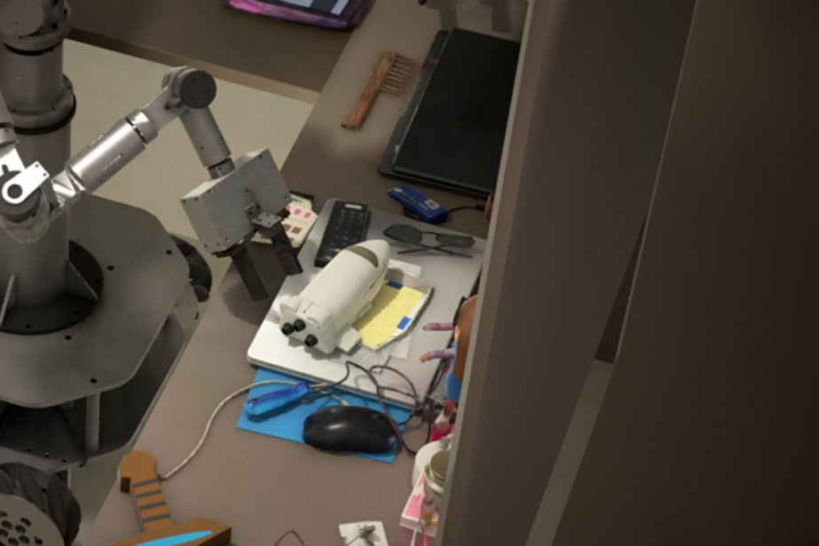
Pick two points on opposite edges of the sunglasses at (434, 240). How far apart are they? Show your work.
Physical size ≈ 11.9 cm
Edge pixels: (390, 238), (474, 243)
Apparent size = √((474 - 390)² + (243 - 238)²) = 84 px
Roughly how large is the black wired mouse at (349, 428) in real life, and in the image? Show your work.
Physical size ≈ 12.3 cm
Edge pixels: (302, 426), (396, 431)
Apparent size = √((396 - 302)² + (431 - 426)²) = 94 px
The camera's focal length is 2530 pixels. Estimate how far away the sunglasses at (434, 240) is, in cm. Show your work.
Distance from the camera = focal length × physical size / apparent size = 2530 × 11.9 / 84 = 358.4 cm
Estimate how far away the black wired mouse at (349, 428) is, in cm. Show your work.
Distance from the camera = focal length × physical size / apparent size = 2530 × 12.3 / 94 = 331.1 cm
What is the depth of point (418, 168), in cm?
373.2
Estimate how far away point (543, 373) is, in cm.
329.9
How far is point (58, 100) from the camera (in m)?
3.945
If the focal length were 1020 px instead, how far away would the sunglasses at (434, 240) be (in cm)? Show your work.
Distance from the camera = focal length × physical size / apparent size = 1020 × 11.9 / 84 = 144.5 cm
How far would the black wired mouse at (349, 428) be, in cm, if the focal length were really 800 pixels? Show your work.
Distance from the camera = focal length × physical size / apparent size = 800 × 12.3 / 94 = 104.7 cm
